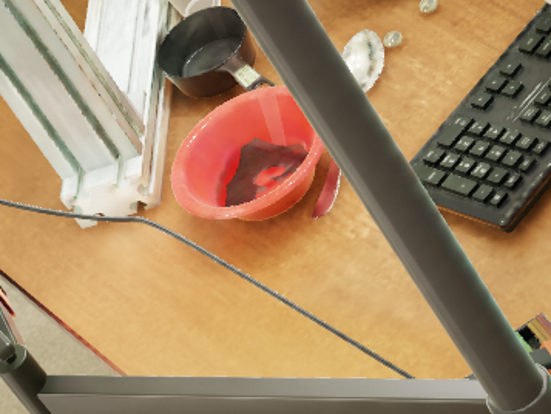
Operator: Find the depth of the red bowl near (x=280, y=145).
Robot: about 2.4 m
Operator: Depth check: which is nearer the camera, the black measuring cup near (x=202, y=53) or pixel (x=87, y=359)?
Robot: the black measuring cup near (x=202, y=53)
Operator: What's the depth of pixel (x=256, y=47) in this frame?
Robot: about 2.5 m
Operator: Along the viewing direction, how far away is pixel (x=156, y=107)?
Robot: about 2.5 m
Operator: What distance separates pixel (x=14, y=19) from the camera?
Robot: about 2.3 m
Operator: Looking at this photo, what's the depth of pixel (x=113, y=65)?
Robot: about 2.5 m
Operator: Pixel (x=195, y=87) — depth?
Robot: about 2.5 m
